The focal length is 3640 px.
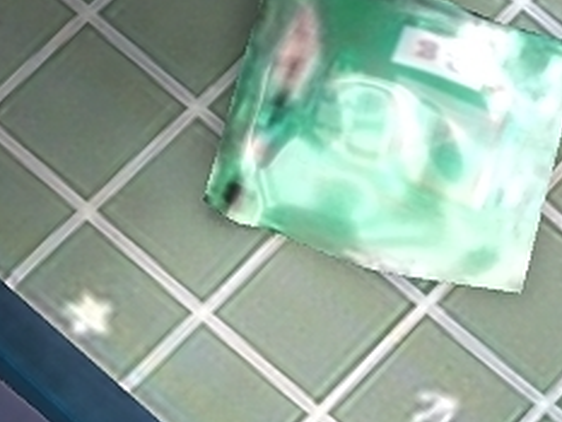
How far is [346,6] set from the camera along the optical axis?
1.171 meters

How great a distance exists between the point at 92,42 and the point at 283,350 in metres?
0.122

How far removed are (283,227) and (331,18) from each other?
0.075 m

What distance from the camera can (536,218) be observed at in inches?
44.92

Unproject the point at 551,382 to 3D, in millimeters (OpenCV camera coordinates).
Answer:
(83, 53, 1121)

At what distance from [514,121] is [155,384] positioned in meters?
0.144

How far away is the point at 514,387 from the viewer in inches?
44.10

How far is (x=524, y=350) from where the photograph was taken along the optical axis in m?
1.125

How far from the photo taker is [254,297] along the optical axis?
44.56 inches

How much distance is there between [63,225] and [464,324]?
0.424 feet

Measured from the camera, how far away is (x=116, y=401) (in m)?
1.119

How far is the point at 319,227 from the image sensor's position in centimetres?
113.9

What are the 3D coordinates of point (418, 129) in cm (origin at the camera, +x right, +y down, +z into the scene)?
(4.3, -2.6, 114.8)

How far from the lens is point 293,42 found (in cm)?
116.2
